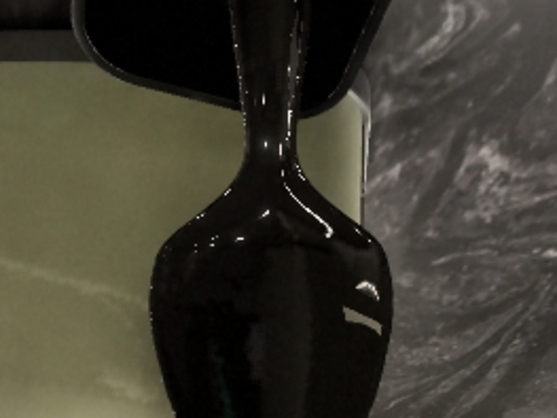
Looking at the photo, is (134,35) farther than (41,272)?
No

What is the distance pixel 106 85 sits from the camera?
257 millimetres

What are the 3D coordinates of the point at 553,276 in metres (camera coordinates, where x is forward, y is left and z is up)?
(0.393, -0.143, -0.035)

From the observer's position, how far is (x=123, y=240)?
0.218 m

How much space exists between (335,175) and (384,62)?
7.6 centimetres

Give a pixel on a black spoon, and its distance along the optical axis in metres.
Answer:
(306,366), 0.180 metres

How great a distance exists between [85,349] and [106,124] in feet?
0.266

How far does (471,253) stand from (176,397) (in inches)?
9.53

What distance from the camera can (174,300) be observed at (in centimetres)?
18.0

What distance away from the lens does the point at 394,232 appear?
37.1 centimetres

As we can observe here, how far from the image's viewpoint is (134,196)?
8.96 inches

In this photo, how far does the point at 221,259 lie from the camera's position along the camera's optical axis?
18.6cm

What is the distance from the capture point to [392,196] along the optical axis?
1.154 ft

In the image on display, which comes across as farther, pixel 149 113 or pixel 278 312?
pixel 149 113

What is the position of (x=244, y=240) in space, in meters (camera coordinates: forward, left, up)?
(0.187, 0.009, -0.008)

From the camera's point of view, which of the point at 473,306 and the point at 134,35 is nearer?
the point at 134,35

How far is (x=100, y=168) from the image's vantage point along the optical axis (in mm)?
234

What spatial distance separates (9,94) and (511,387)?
1.189 ft
